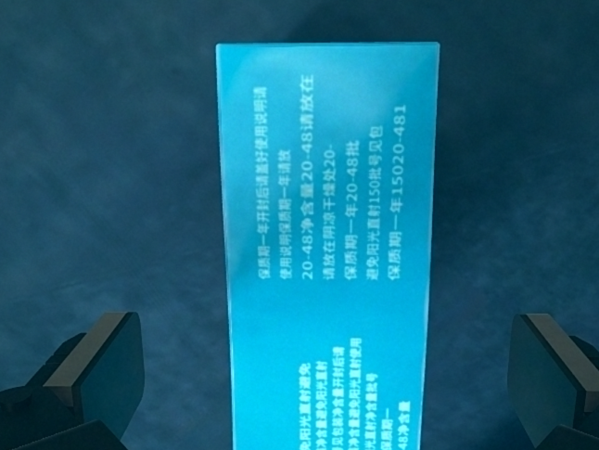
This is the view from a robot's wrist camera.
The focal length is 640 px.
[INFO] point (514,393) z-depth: 14.3 cm
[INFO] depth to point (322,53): 14.6 cm
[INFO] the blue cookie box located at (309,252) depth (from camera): 15.9 cm
